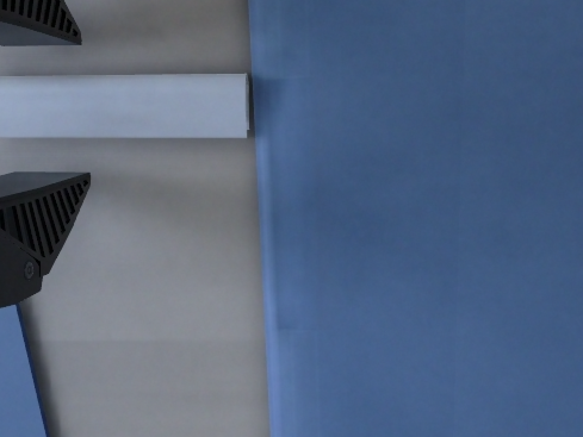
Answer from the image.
Of the point at (97, 422) and the point at (328, 27), the one nearer the lens is the point at (328, 27).
The point at (216, 241) sits 8.5 inches from the camera.
Relative to the camera, the point at (417, 188) sits at a depth of 8.1 inches.
Measured point to point, the point at (273, 112) and the point at (328, 27) are 1.3 inches apart.
Judging by eye, the point at (222, 243) is 8.5 inches from the camera.
